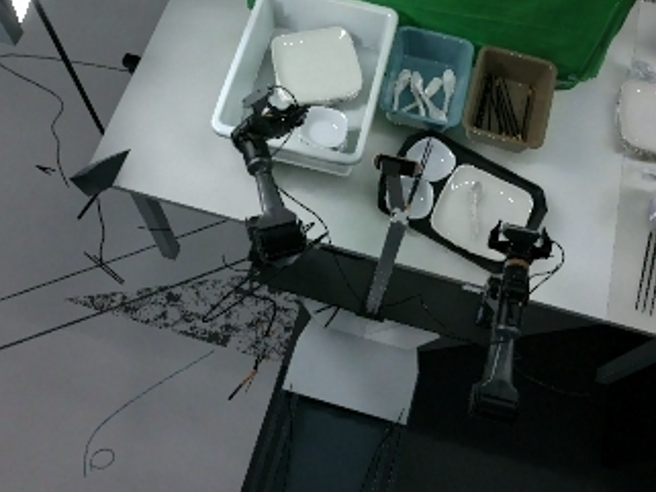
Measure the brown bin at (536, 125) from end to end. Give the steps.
Actual span ≈ 22.8 cm
Edge pixels: (470, 90), (549, 110)
Span in the image = √((549 − 470)² + (110 − 90)²) = 81 px
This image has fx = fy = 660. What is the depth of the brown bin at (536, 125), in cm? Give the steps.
Distance from the camera = focal length × actual span ÷ span in the image = 660 × 22.8 ÷ 81 = 185.8 cm
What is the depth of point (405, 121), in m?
1.862
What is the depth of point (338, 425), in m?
1.588
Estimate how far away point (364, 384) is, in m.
1.601
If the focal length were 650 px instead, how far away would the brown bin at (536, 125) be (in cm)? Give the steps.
Distance from the camera = focal length × actual span ÷ span in the image = 650 × 22.8 ÷ 81 = 183.0 cm
